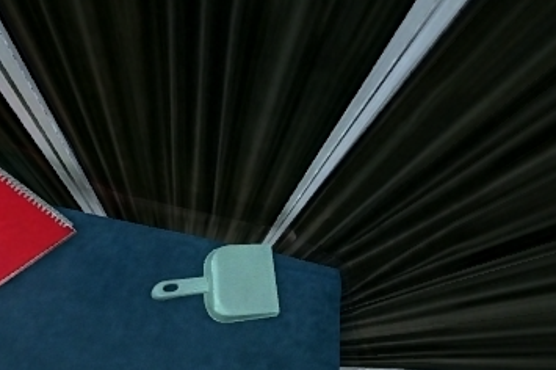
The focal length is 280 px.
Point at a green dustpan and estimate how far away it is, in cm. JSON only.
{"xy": [241, 297], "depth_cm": 49.3}
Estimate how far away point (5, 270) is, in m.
0.390
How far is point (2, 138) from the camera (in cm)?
52.2
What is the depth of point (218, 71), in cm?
39.0
